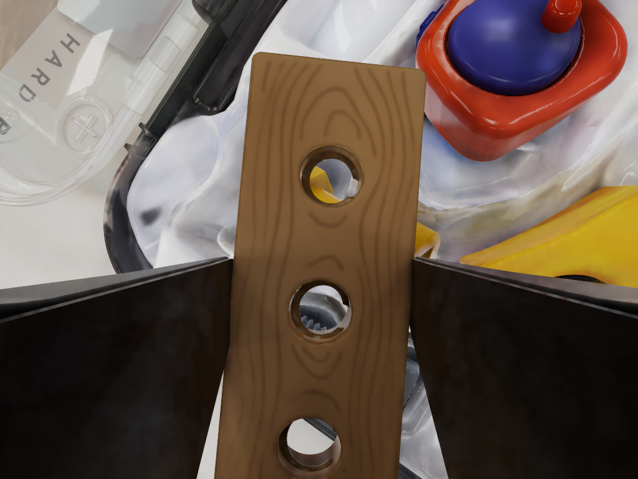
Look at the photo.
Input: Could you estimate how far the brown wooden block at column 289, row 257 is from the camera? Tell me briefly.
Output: About 0.092 m from the camera.
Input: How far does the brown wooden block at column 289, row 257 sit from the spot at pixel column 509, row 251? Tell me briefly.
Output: 0.080 m or so.
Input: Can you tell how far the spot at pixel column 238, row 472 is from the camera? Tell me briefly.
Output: The depth is 0.091 m.
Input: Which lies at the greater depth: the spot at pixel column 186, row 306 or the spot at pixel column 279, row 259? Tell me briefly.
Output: The more distant is the spot at pixel column 279, row 259.
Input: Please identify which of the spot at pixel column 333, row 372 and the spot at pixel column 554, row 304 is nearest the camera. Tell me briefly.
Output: Closer: the spot at pixel column 554, row 304
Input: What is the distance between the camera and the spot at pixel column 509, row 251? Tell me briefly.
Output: Looks like 0.134 m.
